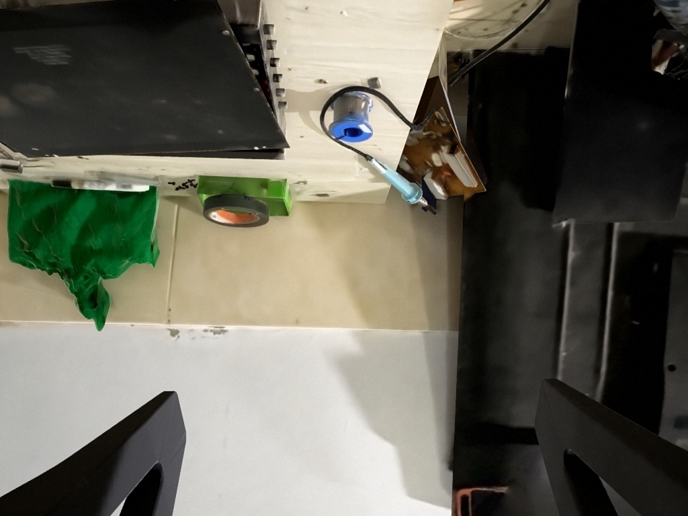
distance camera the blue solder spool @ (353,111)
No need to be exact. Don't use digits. Fifty-six centimetres.
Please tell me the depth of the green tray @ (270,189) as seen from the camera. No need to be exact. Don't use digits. Eighty centimetres.
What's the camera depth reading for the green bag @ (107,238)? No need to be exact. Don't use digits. Eighty-three centimetres.
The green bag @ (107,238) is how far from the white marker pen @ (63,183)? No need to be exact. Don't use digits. Eleven centimetres.
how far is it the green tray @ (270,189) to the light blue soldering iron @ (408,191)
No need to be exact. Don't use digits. Twenty-one centimetres.
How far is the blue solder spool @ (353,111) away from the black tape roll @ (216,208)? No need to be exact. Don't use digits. Thirty-three centimetres.
